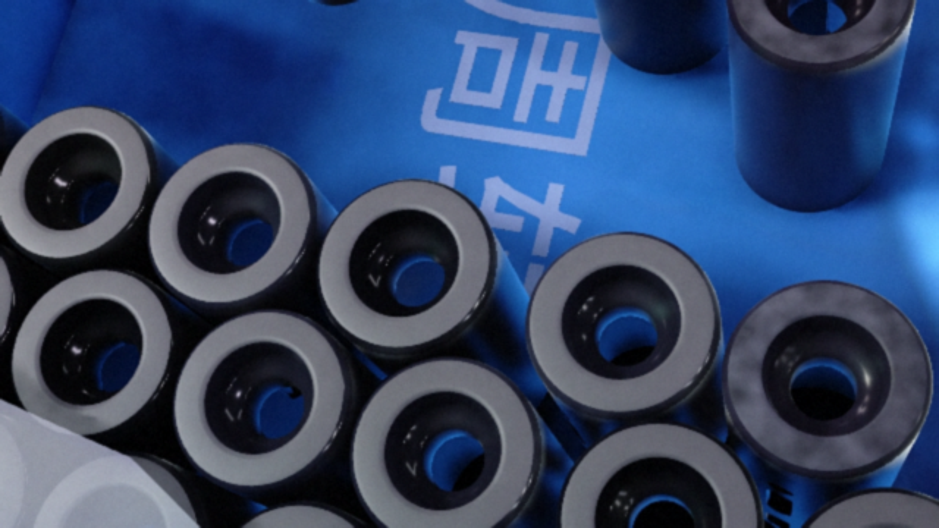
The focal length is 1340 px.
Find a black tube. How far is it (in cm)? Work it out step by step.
Position in the image: (787, 123)
Edge pixels: (732, 106), (893, 106)
Apparent size = 893 − 732 = 161 px
True size ≈ 4.9 cm
Distance = focal length × true size ÷ apparent size = 1340 × 4.9 ÷ 161 = 40.8 cm
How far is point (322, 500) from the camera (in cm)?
38.6
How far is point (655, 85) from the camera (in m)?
0.497
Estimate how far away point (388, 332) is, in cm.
36.6
